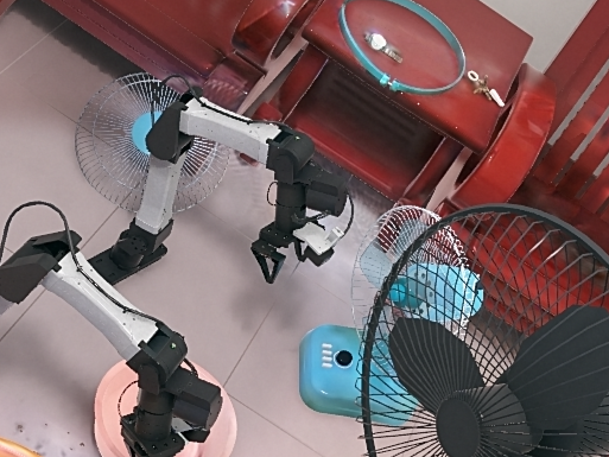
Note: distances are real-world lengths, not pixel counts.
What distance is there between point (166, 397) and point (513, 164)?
36.59 inches

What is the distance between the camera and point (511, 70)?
2647 mm

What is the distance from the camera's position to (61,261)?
5.482 feet

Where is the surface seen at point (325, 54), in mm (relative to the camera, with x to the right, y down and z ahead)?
(47, -389, 2417)

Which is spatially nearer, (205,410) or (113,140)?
(205,410)

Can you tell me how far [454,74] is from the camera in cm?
252.3

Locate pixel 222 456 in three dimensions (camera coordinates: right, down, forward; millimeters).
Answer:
(-150, 420, 2051)

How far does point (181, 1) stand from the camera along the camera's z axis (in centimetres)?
247.4

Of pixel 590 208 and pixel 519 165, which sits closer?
pixel 519 165

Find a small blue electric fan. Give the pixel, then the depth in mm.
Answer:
(322, 344), 2352 mm

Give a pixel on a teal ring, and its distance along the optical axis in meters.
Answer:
(372, 69), 2.374 meters

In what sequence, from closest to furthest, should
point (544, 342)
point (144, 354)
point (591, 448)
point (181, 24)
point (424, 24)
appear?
1. point (544, 342)
2. point (591, 448)
3. point (144, 354)
4. point (181, 24)
5. point (424, 24)

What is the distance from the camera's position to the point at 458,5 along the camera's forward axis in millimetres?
2731

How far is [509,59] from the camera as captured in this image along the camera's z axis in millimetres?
2675

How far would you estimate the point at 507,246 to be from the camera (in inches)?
95.87

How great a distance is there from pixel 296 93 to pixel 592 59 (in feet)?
2.449

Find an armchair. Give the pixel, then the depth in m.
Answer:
[157,19], 2.399 m

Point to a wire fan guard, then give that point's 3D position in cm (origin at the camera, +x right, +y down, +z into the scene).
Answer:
(137, 137), at (-36.7, -20.2, 242.1)

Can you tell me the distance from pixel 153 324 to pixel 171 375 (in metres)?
0.090

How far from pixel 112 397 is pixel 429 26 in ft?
3.790

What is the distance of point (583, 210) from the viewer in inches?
107.65
